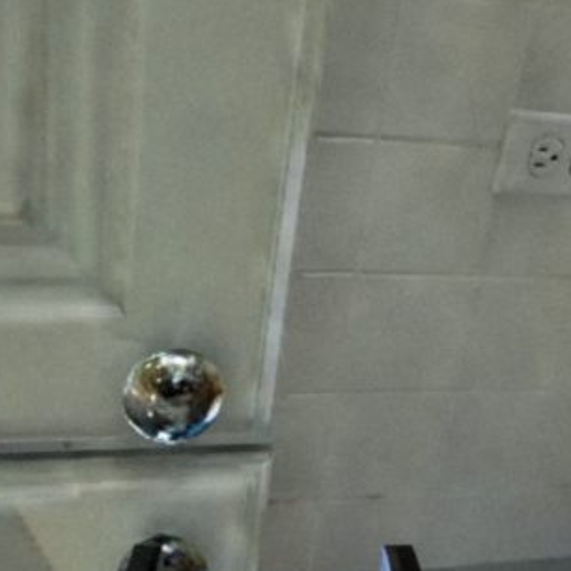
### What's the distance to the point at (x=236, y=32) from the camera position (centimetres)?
23.4 cm

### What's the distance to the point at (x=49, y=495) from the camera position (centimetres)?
29.3 cm

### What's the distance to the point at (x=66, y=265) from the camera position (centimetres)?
26.2 cm

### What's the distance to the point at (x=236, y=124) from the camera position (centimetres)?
24.6 cm

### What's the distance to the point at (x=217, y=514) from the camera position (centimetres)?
31.2 cm

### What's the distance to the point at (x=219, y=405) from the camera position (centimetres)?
26.4 cm

